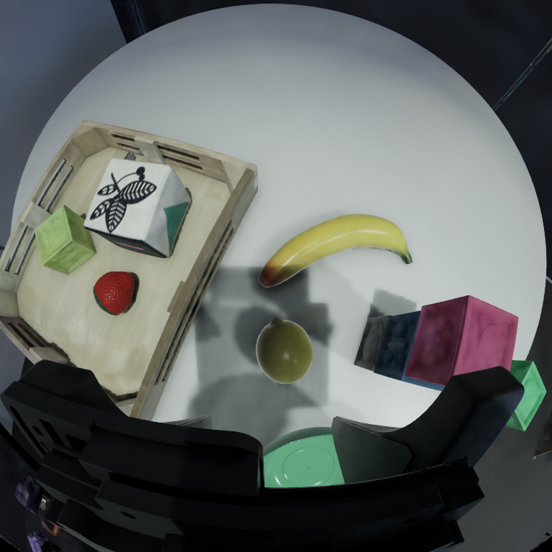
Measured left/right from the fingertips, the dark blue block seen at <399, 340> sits four inches to the right.
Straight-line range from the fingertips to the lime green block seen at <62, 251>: eleven inches.
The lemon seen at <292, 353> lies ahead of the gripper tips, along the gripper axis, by three inches.
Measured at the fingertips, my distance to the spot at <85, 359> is ten inches.
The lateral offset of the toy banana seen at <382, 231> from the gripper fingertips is five inches to the right.
